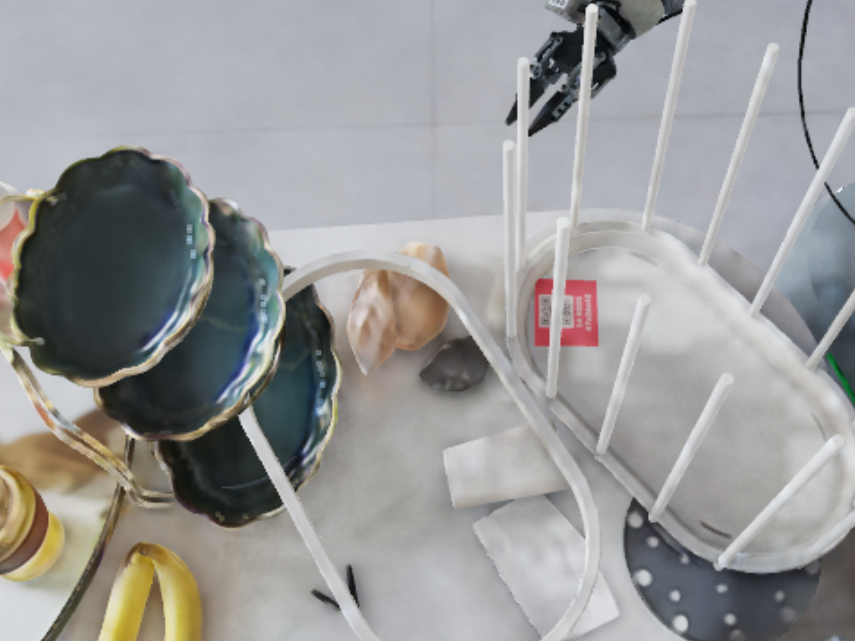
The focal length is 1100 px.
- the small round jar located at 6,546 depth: 918 mm.
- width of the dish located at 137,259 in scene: 148 mm.
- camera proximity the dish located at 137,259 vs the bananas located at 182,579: The dish.
